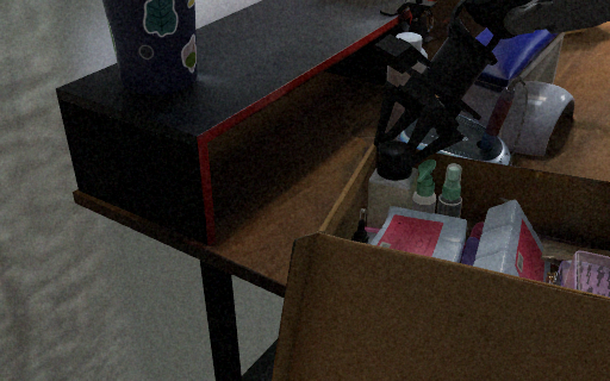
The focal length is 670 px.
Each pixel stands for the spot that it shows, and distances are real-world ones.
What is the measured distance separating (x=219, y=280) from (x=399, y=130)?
527 mm

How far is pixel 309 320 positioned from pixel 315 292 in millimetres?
30

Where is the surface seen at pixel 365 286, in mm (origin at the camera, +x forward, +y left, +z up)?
(668, -60, -96)

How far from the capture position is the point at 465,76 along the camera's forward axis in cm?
77.0

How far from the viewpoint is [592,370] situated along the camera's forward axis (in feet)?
1.968

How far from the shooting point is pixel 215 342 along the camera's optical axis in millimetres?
1319

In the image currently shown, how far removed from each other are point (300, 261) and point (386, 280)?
8.8 cm

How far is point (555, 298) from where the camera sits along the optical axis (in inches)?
24.12

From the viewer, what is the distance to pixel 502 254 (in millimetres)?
689

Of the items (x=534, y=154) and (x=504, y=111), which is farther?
(x=534, y=154)

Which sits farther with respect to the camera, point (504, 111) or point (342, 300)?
point (504, 111)

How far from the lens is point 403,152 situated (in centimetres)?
79.9

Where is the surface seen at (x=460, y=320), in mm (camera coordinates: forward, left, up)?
(636, -148, -124)

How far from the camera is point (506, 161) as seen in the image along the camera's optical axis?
91.0 centimetres

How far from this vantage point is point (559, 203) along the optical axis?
0.803 meters

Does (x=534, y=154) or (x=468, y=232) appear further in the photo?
(x=534, y=154)

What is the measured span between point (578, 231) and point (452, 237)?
0.592 feet
